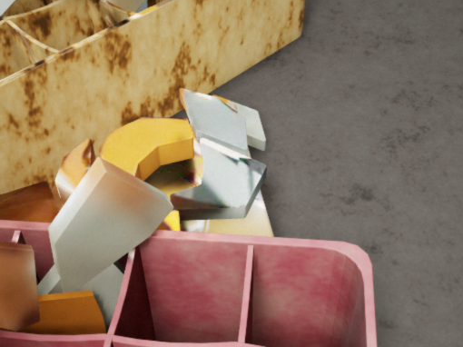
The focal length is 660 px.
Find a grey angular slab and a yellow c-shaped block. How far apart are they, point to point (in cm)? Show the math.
Grey angular slab: pixel (233, 196), depth ≈ 47.5 cm
Yellow c-shaped block: pixel (123, 150), depth ≈ 48.9 cm
Difference across the image ≈ 9.0 cm
Depth difference = 48.9 - 47.5 = 1.4 cm
Total distance = √(difference across the image² + depth difference²) = √(9.0² + 1.4²) = 9.1 cm
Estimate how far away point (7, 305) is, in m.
0.329
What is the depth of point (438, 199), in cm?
56.9
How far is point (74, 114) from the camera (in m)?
0.527
